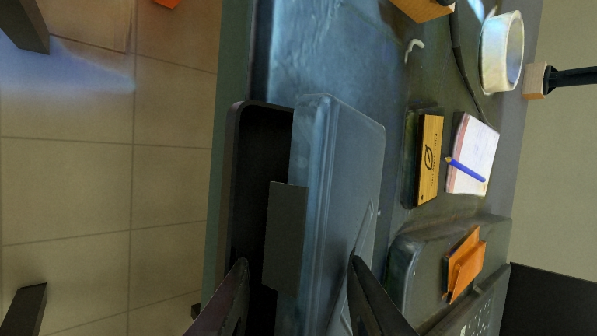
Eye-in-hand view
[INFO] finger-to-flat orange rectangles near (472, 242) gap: 9.5 inches.
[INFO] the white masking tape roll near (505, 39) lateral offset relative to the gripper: Right by 8.7 inches.
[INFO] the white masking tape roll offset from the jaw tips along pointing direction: 9.4 inches.
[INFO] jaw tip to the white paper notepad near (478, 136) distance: 11.6 inches.
